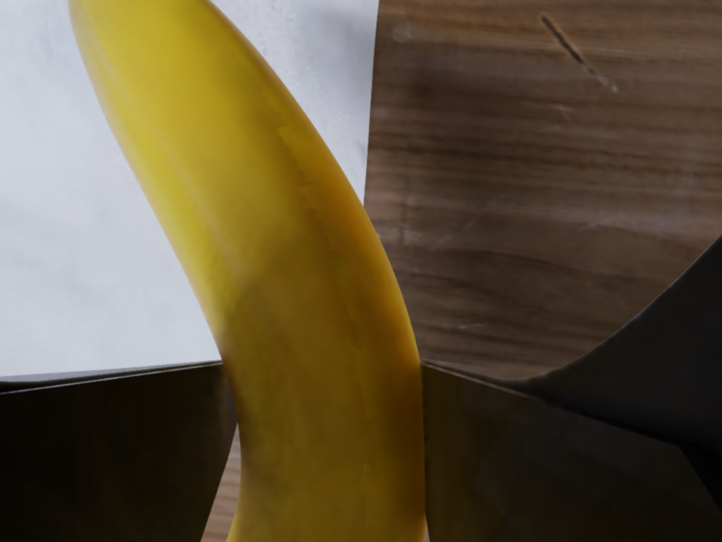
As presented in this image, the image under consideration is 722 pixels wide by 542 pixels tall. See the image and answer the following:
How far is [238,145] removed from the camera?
8.0cm

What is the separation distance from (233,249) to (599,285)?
0.535ft

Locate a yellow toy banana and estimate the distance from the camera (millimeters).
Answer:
(290, 222), 81 millimeters

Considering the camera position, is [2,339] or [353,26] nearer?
[353,26]

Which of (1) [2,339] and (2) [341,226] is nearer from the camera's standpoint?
(2) [341,226]

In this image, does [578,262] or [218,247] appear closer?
[218,247]

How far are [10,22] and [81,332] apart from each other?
0.376 feet

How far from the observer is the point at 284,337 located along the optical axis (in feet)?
0.27

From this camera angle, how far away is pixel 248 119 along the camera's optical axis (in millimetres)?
81

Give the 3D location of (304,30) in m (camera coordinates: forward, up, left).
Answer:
(0.186, 0.086, 0.020)

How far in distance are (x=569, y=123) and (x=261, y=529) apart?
0.545 feet

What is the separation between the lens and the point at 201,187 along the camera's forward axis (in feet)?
0.26

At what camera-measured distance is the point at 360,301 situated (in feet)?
0.28

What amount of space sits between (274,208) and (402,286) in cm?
12.6

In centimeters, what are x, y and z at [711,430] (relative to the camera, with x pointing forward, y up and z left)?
(2.0, -0.6, -1.3)

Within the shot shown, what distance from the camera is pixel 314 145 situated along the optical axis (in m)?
0.09

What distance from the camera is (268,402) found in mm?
85

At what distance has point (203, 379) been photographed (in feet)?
0.29
